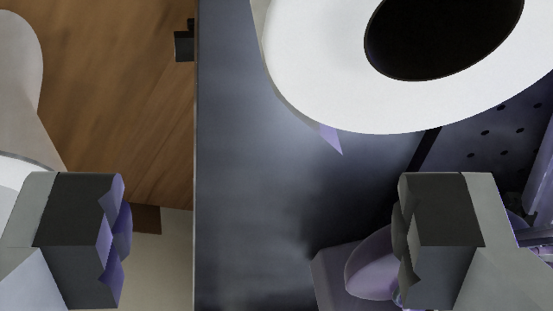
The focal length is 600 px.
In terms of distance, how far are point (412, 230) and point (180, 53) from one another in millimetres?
1164

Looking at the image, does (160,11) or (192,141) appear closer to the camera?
(160,11)

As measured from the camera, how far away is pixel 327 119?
0.663 feet

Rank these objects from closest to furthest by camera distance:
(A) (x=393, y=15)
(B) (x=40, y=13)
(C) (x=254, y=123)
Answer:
(A) (x=393, y=15) < (C) (x=254, y=123) < (B) (x=40, y=13)

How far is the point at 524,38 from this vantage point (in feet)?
0.61

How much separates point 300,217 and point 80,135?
1.14 m

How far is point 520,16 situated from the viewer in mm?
177

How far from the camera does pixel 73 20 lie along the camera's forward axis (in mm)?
1203

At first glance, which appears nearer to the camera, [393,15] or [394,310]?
[393,15]

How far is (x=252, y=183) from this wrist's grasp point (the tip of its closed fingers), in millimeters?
315

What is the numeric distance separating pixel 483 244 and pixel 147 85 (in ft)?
4.44

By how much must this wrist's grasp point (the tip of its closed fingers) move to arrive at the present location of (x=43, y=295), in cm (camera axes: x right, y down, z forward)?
(-3.3, 1.5, -1.5)

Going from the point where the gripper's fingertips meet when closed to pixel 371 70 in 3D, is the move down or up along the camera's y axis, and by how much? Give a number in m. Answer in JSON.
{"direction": "up", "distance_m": 0.032}

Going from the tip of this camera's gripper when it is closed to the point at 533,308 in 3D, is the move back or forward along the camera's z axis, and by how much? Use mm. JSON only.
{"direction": "back", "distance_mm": 27}

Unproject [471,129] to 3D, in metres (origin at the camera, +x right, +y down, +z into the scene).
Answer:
(0.126, -0.017, 0.388)

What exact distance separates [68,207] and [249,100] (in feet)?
0.85

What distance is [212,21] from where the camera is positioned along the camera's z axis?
0.29m

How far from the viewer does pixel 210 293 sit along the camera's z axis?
0.57m

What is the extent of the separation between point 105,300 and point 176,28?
121.7cm

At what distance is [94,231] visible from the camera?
0.09 metres

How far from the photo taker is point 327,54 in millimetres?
176

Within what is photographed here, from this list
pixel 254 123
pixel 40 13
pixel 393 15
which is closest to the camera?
pixel 393 15

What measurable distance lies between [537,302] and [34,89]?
1.24 meters

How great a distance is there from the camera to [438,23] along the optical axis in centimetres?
20.4

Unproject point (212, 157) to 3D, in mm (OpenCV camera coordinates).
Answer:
(-42, 1, 389)

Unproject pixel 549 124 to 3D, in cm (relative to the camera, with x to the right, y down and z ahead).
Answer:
(17.5, -2.0, 38.6)

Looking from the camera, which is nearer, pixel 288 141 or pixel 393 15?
pixel 393 15
